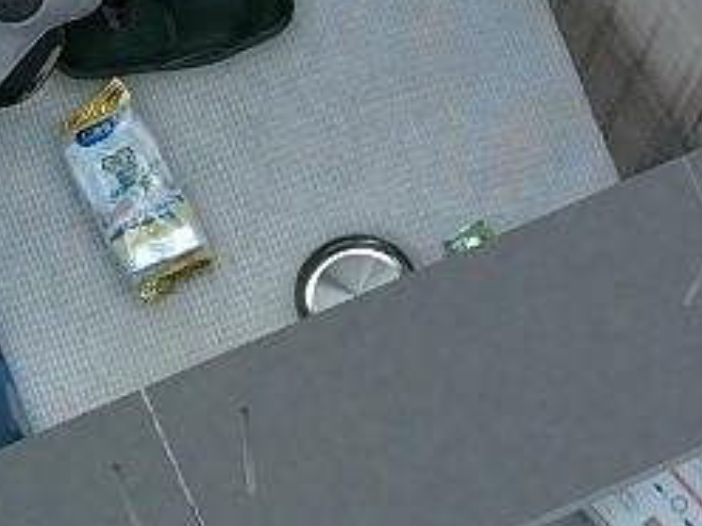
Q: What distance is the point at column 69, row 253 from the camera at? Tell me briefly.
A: The depth is 3.85 m.
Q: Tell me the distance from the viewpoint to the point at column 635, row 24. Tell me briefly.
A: Depth: 3.91 m.
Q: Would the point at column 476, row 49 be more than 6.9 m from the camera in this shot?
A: No.
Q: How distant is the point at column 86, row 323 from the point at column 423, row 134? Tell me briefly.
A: Around 0.43 m, point to point.
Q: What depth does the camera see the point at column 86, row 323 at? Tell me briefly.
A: 3.84 m or so.
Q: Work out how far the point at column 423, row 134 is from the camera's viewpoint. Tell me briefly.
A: I'd estimate 3.89 m.
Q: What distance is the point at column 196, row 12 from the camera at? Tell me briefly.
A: That's 3.83 m.
